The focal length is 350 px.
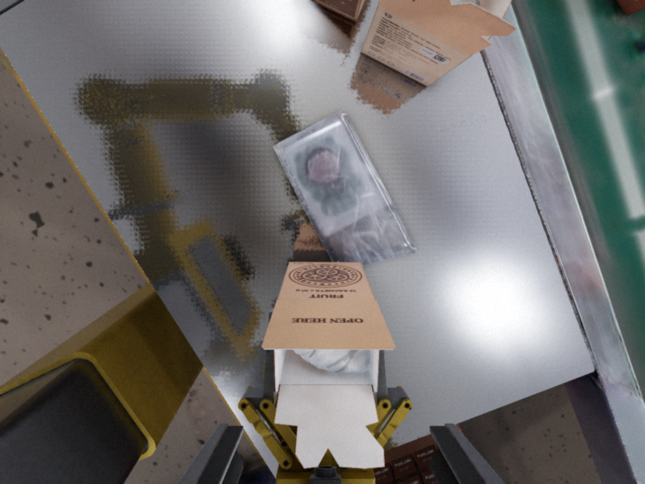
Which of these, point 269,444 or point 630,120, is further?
point 630,120

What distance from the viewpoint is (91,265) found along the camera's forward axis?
115.7 cm

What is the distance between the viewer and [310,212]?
36.4 cm

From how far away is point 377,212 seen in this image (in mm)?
364

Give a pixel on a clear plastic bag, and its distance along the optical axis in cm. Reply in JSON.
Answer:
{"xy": [326, 189], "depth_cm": 35.7}

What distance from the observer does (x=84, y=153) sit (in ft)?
1.164

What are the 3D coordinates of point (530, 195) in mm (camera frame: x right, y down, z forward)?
(217, -49, 366)

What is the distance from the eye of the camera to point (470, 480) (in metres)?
0.130

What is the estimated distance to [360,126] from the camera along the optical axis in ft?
1.149

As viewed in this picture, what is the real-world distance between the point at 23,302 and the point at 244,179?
1.274m

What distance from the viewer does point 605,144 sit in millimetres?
355

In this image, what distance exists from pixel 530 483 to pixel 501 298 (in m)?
1.438

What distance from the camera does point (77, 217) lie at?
1120mm

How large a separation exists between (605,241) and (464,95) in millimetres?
221

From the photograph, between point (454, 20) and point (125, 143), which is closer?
point (454, 20)

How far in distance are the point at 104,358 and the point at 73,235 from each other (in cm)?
91.2

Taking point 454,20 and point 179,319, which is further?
point 179,319

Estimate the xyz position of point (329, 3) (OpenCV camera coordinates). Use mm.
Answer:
(6, -214, 313)

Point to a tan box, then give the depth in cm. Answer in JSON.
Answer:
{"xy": [340, 344], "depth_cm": 19.2}
